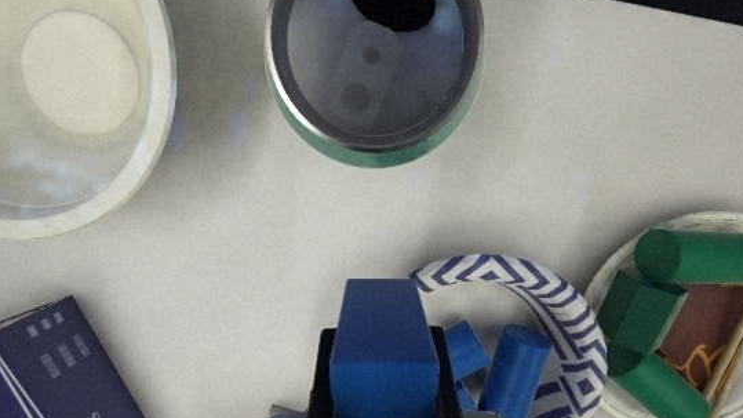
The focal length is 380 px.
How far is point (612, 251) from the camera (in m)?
0.236
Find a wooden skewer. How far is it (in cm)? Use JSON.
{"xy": [739, 327], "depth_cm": 22.2}
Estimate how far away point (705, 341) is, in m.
0.232
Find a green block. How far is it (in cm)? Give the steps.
Pixel: (626, 311)
Edge pixels: (623, 346), (653, 281)
Size in pixels = sqrt((653 - 623)^2 + (346 - 281)^2) = 72 px
True size ≈ 3.9 cm
Distance from the camera = focal length * true size / size in pixels = 380 * 3.9 / 72 = 20.6 cm
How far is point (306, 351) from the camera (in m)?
0.252
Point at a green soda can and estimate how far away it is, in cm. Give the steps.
Pixel: (363, 84)
Edge pixels: (265, 42), (485, 42)
Size in pixels = 485 - 265 = 220 px
True size ≈ 5.6 cm
Distance from the camera = focal length * true size / size in pixels = 380 * 5.6 / 220 = 9.7 cm
